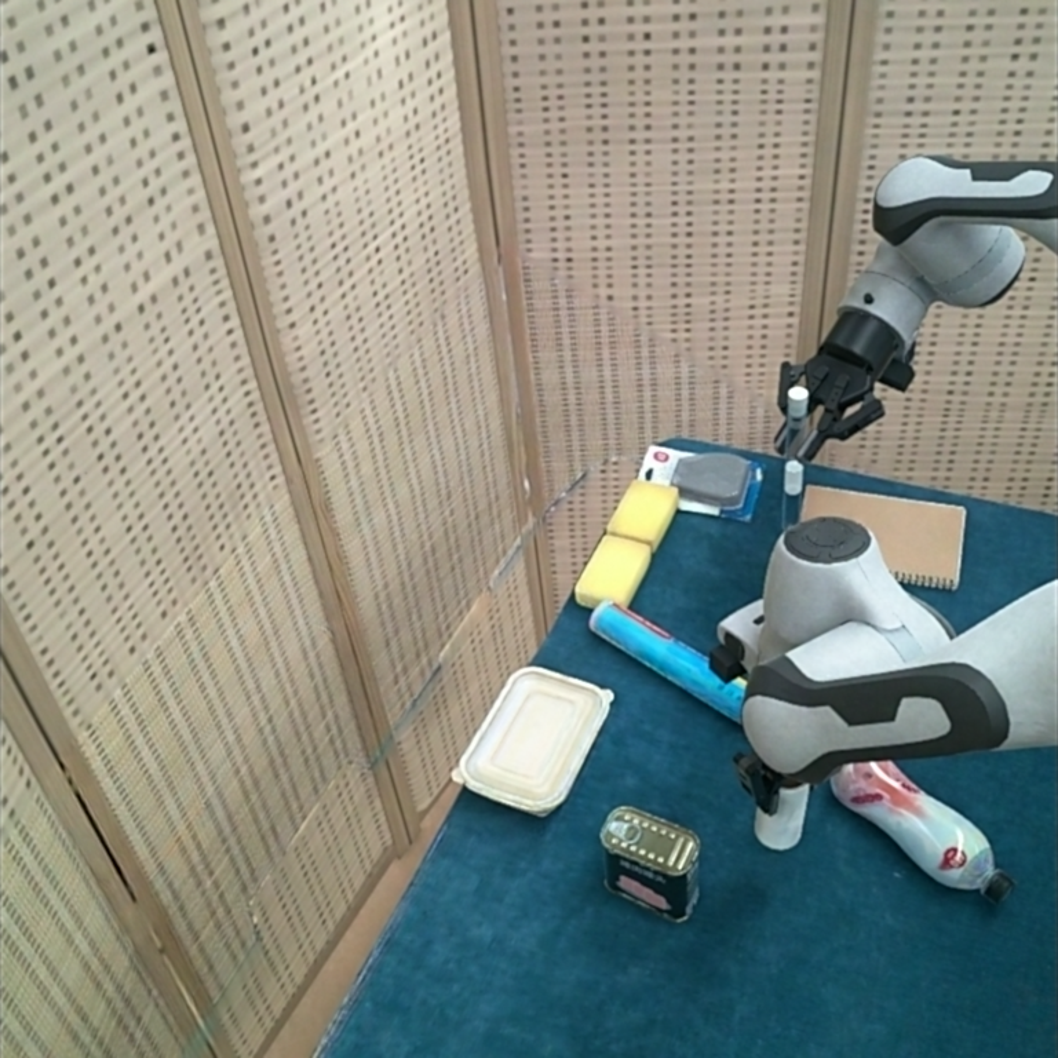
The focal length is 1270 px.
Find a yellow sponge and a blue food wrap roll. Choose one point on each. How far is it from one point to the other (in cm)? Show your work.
Yellow sponge: pixel (652, 520), depth: about 170.3 cm
Blue food wrap roll: pixel (693, 671), depth: about 150.0 cm
Offset across the image: about 18.3 cm
Depth offset = 170.3 - 150.0 = 20.3 cm
Total distance = sqrt(offset across the image^2 + depth offset^2) = sqrt(18.3^2 + 20.3^2) = 27.3 cm
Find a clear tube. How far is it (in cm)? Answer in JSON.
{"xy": [792, 498], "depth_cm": 145.7}
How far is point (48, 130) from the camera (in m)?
1.16
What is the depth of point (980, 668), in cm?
79.1
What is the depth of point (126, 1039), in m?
1.57
